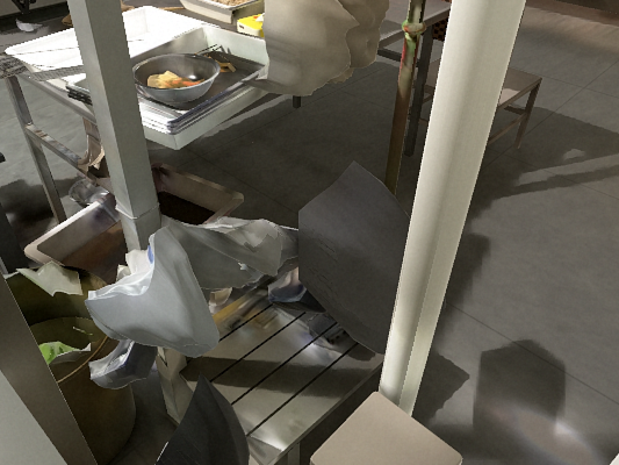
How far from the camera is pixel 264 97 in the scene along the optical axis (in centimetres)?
109.6

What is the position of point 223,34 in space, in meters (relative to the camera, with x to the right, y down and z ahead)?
(-0.194, -0.445, 1.160)

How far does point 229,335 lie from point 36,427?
909mm

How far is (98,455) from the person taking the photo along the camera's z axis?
39.13 inches

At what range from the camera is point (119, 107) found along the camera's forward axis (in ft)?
2.122

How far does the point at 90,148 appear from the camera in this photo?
1.212 m

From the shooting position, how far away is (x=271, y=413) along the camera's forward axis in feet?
3.117

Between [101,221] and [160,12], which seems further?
[101,221]

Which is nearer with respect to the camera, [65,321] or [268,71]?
[268,71]

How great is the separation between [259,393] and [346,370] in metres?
0.177

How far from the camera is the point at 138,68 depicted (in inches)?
39.94

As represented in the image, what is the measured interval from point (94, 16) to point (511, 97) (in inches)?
57.83

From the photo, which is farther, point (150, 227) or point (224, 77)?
point (224, 77)

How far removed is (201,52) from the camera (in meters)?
1.176

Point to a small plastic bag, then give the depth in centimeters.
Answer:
(108, 371), 76.5 centimeters

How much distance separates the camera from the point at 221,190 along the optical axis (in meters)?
1.488

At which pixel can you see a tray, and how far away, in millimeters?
[77,236], 1379 millimeters

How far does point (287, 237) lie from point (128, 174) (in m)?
0.251

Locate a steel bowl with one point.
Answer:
[192,66]

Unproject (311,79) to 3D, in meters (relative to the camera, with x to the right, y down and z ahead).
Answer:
(0.004, -0.284, 0.968)
